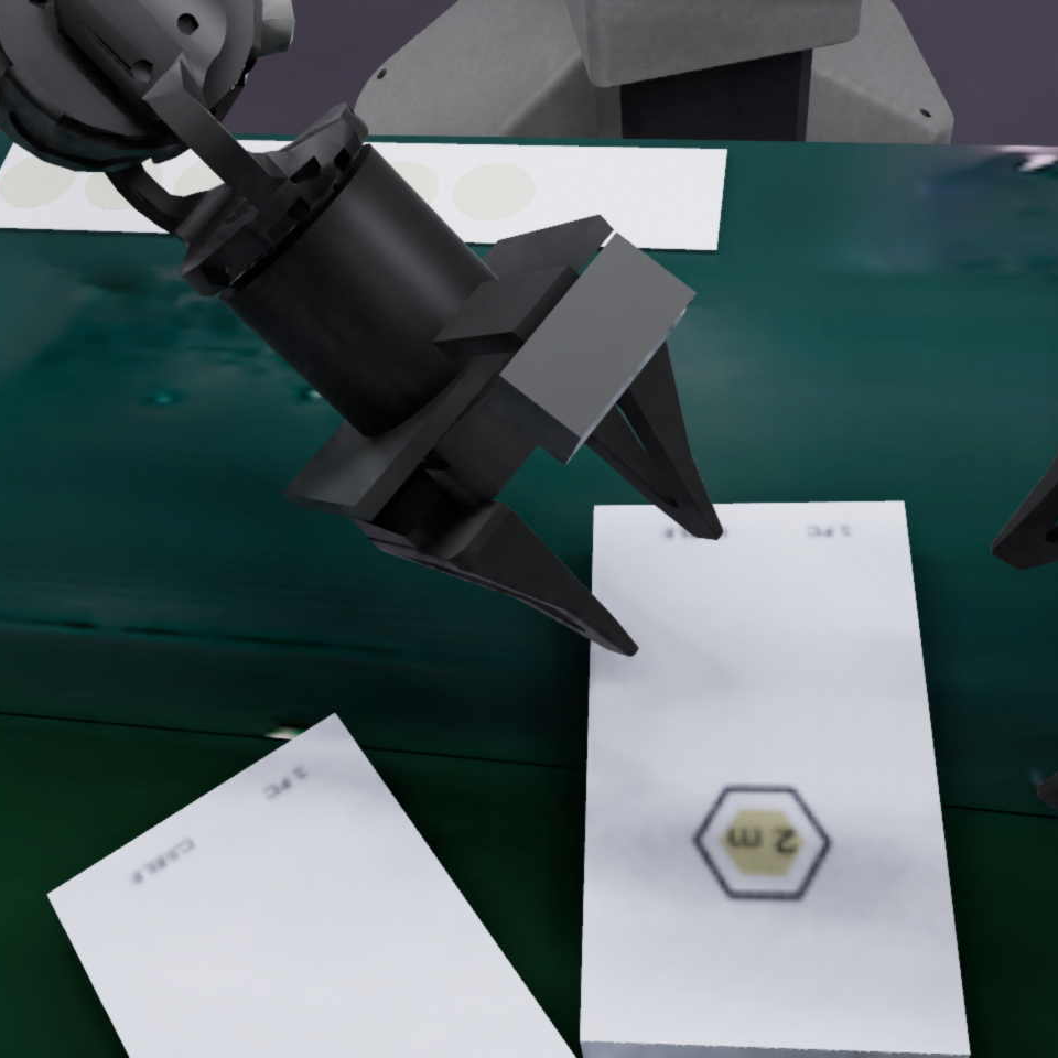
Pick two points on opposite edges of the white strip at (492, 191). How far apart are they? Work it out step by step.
Physical size: about 3.8 cm
Edges: (452, 191), (535, 191)
Size in pixels = 535 - 452 = 83 px
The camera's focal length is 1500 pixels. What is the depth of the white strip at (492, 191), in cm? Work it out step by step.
Depth = focal length * physical size / size in pixels = 1500 * 3.8 / 83 = 68.7 cm
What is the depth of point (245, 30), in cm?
35.6
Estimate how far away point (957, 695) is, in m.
0.511
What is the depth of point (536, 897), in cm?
49.0
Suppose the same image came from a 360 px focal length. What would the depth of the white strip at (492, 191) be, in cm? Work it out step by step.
Depth = focal length * physical size / size in pixels = 360 * 3.8 / 83 = 16.5 cm
